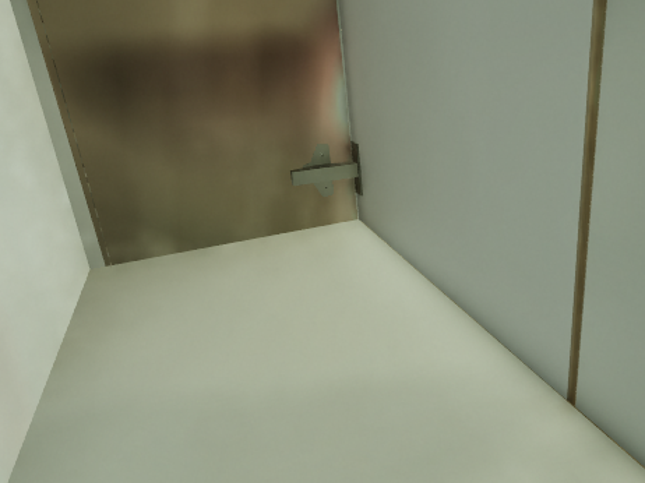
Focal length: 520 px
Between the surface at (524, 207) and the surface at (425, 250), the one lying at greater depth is the surface at (425, 250).
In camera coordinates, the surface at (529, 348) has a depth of 31.5 cm.
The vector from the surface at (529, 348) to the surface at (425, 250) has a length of 15.5 cm.
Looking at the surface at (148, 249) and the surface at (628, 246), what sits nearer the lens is the surface at (628, 246).
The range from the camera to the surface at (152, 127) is 55.0 cm.
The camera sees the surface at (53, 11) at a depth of 50.0 cm.
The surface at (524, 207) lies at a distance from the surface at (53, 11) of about 45.2 cm.
